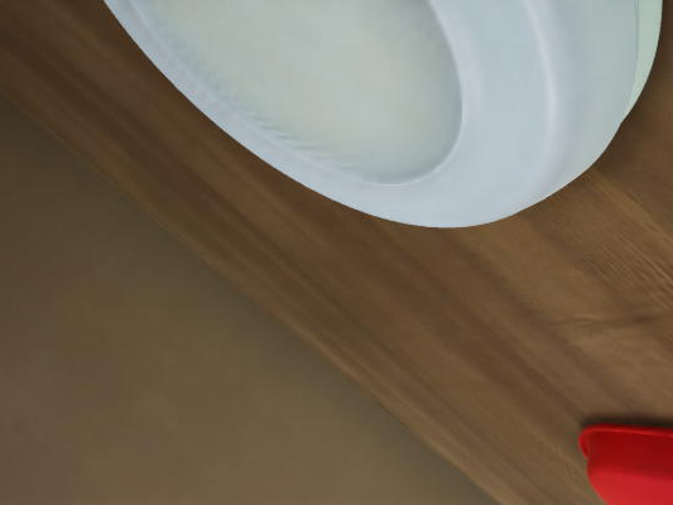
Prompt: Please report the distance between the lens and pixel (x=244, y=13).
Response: The depth is 23.0 cm.

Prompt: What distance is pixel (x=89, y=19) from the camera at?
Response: I'd say 39.5 cm.

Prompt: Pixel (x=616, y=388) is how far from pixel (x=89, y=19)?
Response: Somewhere around 29.2 cm.

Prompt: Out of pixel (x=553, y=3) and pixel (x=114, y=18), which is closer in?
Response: Pixel (x=553, y=3) is the nearer one.

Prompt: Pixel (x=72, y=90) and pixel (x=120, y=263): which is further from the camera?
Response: Pixel (x=120, y=263) is the more distant one.

